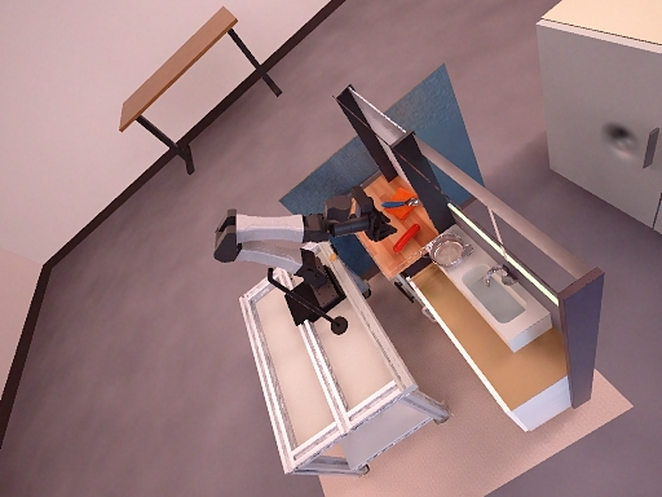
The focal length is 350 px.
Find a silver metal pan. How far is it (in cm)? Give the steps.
Pixel: (444, 253)
Endpoints: (433, 261), (462, 240)
Size in pixels = sqrt((462 - 433)^2 + (261 - 240)^2) = 36 px
True size: about 9.9 cm
Depth = focal length * true size / size in pixels = 350 * 9.9 / 36 = 96.2 cm
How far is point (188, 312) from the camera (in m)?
2.388
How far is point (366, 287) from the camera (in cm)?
161.1
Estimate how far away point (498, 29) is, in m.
2.157
